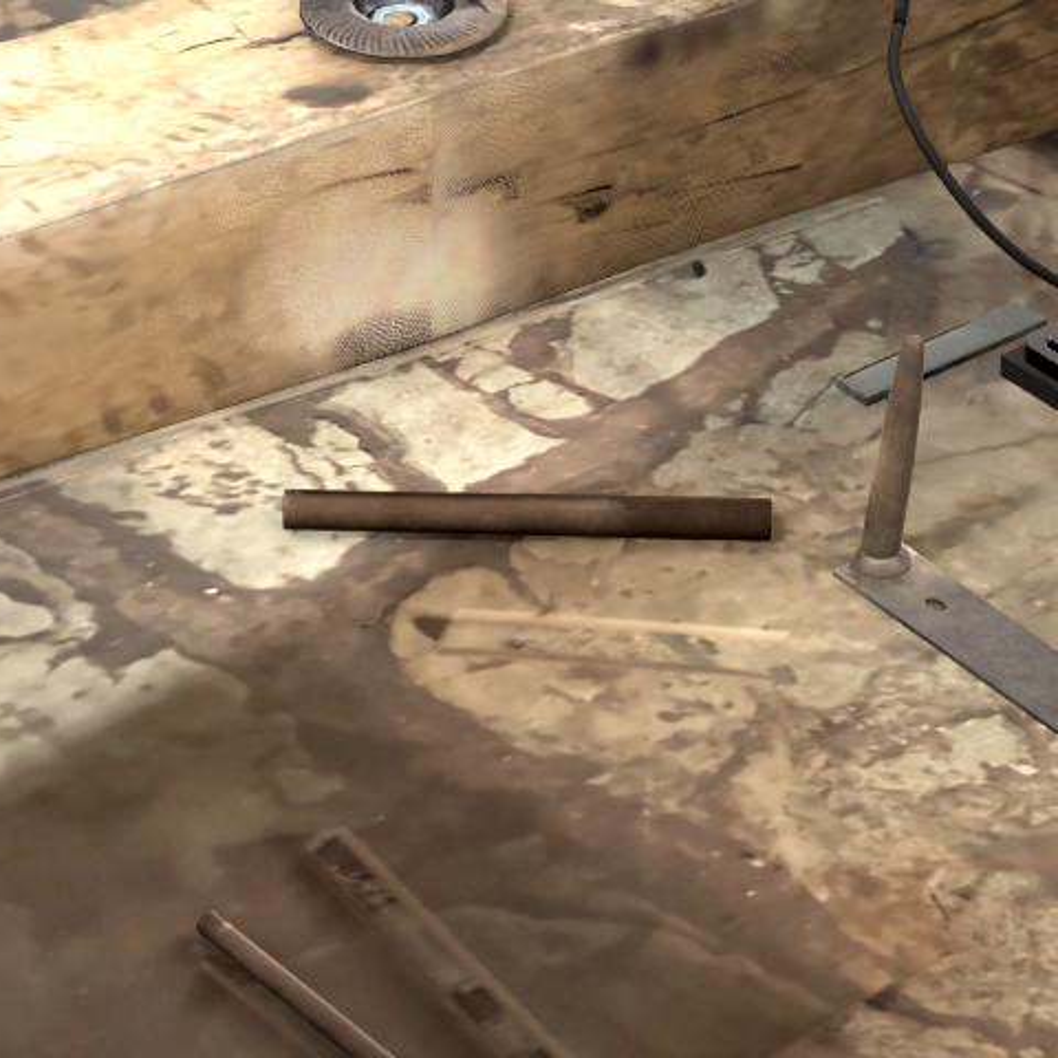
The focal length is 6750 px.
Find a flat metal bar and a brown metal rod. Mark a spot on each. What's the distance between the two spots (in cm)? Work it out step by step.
Flat metal bar: pixel (937, 362), depth ≈ 355.4 cm
Brown metal rod: pixel (327, 510), depth ≈ 342.8 cm
Offset in the image plane ≈ 33.3 cm
Depth offset = 355.4 − 342.8 = 12.6 cm
Total distance = √(offset in the image plane² + depth offset²) = √(33.3² + 12.6²) = 35.6 cm
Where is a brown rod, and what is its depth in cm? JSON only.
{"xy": [256, 957], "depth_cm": 312.6}
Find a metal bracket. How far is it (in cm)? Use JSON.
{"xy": [1001, 657], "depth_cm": 333.1}
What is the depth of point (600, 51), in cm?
354.9
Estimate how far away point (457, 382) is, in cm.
355.9
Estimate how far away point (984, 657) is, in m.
3.33
